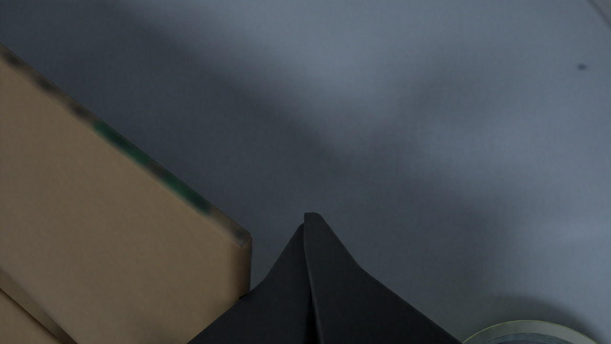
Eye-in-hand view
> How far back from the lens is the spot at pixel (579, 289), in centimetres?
~31.7 centimetres
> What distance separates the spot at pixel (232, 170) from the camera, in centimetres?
~38.2 centimetres
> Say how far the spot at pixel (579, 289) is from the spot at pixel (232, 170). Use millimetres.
~197 millimetres
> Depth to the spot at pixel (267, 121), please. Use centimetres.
~38.7 centimetres
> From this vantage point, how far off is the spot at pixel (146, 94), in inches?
~16.3 inches
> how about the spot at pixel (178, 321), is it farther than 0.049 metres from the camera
Yes
